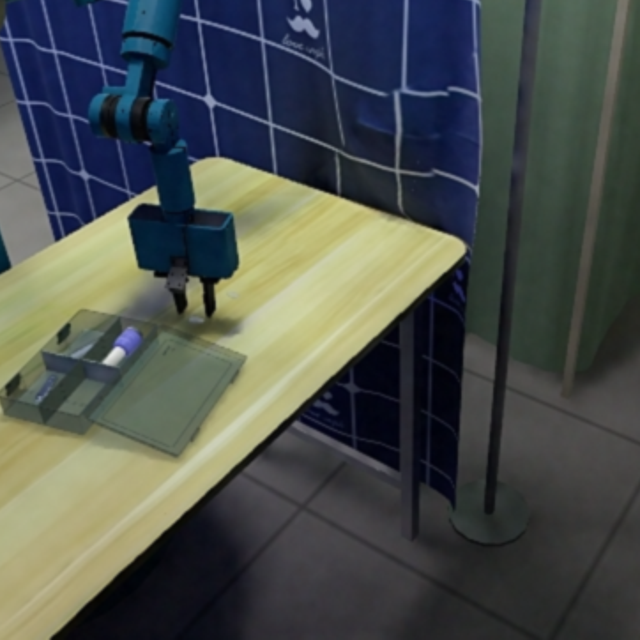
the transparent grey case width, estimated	27 cm
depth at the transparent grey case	120 cm
